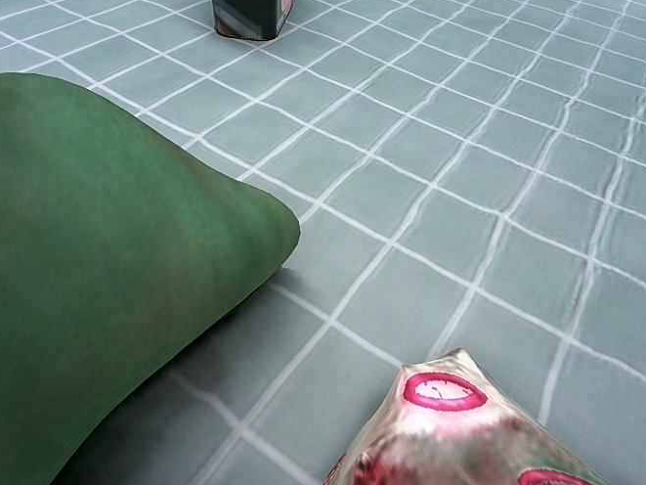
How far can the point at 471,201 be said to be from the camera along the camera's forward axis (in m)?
0.208

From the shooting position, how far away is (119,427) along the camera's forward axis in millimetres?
131

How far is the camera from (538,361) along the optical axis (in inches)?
6.07

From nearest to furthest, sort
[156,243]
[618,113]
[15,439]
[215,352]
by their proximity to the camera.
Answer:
1. [15,439]
2. [156,243]
3. [215,352]
4. [618,113]

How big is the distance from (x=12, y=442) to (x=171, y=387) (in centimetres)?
5.3

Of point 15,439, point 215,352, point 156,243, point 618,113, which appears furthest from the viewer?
point 618,113

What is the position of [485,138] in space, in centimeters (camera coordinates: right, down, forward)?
(9.4, -6.1, 24.3)

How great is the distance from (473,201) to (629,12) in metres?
0.345

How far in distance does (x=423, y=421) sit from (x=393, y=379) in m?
0.034

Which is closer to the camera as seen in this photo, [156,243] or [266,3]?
[156,243]

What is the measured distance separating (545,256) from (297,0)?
282mm

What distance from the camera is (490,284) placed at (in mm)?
176

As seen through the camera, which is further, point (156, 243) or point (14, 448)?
point (156, 243)

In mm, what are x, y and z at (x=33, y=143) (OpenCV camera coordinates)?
(-68, -23, 99)

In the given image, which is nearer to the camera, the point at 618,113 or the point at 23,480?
the point at 23,480

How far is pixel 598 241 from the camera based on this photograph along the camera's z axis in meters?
0.197

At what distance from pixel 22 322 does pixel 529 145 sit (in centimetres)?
24.9

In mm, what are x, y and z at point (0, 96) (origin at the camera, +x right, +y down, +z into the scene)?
(-77, -35, 102)

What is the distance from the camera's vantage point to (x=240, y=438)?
13.1 centimetres

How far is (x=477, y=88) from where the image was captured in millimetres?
281

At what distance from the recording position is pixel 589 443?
5.38 inches

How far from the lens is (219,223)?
125 mm

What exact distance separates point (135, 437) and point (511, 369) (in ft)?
0.418
